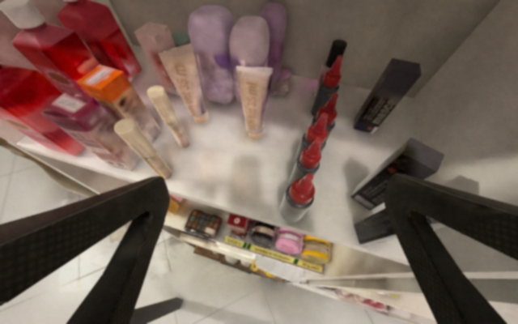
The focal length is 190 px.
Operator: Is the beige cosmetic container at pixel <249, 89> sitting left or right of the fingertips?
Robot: Left.
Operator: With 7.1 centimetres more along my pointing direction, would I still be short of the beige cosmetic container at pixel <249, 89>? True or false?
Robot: True.
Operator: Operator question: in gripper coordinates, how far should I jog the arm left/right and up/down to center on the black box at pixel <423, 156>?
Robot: Right by 13.4 centimetres and down by 3.0 centimetres.
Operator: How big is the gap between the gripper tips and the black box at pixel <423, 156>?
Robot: Approximately 15.8 centimetres.
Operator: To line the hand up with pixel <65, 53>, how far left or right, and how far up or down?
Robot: Left by 26.8 centimetres and up by 4.2 centimetres.
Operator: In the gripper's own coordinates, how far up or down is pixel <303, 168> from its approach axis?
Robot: Down by 6.5 centimetres.
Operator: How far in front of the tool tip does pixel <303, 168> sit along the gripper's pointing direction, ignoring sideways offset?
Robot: Approximately 11.2 centimetres.
